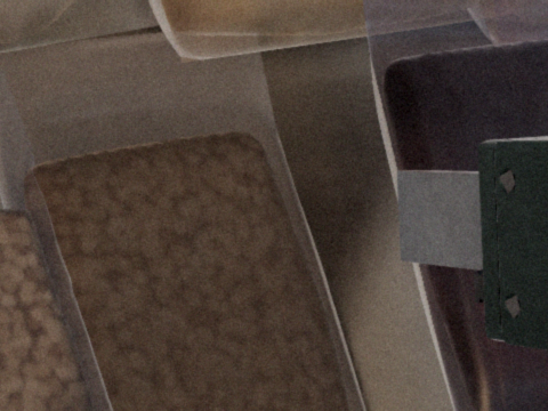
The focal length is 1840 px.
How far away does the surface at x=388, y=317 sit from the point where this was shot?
Around 0.537 meters.
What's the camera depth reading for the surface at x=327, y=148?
Around 0.546 meters.
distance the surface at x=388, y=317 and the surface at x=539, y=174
Around 0.164 meters.
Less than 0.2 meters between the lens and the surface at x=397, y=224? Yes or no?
No.
